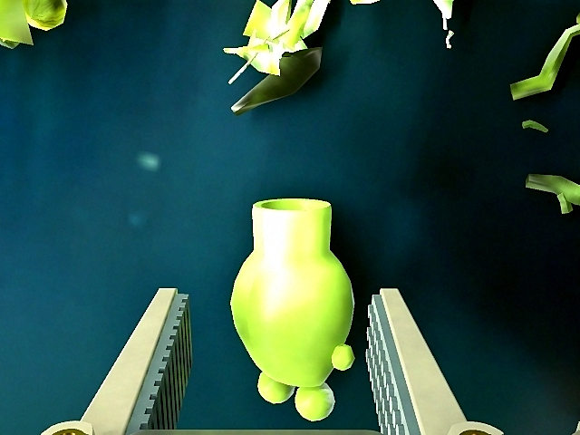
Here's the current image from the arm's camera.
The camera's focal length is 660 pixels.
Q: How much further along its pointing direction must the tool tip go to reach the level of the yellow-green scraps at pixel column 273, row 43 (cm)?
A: Approx. 2.3 centimetres.
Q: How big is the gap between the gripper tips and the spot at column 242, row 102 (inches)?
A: Estimated at 2.2 inches.
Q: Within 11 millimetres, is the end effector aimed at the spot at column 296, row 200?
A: no
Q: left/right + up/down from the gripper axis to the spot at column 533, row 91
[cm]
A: Shift 6.4 centimetres right and 5.3 centimetres up.
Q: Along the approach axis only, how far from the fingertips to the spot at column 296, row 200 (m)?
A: That'd be 0.027 metres.
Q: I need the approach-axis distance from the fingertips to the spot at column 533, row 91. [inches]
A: 1.0 inches or so.
